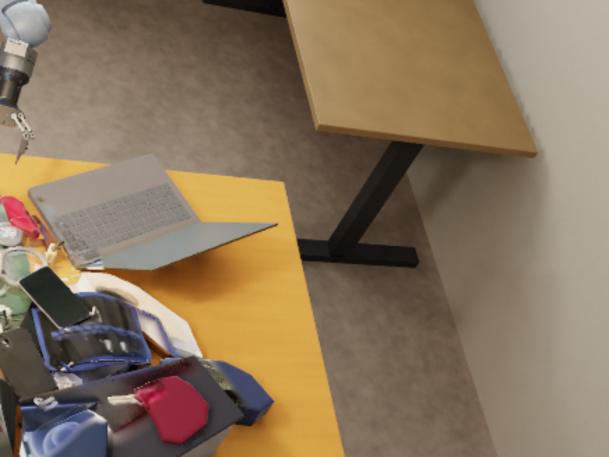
Estimate the camera's range to the blue packaging at (x=62, y=454). Use m. Reply in plain English. -> Depth: 1.66 metres.
what's the real distance the long dark box at (x=129, y=442) to the grey laptop at (x=85, y=208)
Use m. Reply in plain English. -> That's roughly 0.61 metres.
Could you estimate how far point (x=204, y=234) is from the camera? Use m. Reply in plain English. -> Approximately 2.10 metres.
Next: the grey laptop at (x=85, y=208) or the long dark box at (x=129, y=442), which is closer to the camera? Reply in plain English. -> The closer one is the long dark box.
What's the depth to point (x=169, y=144)? Use m. Reply in plain English. -> Point (x=169, y=144) sits about 3.39 metres away.
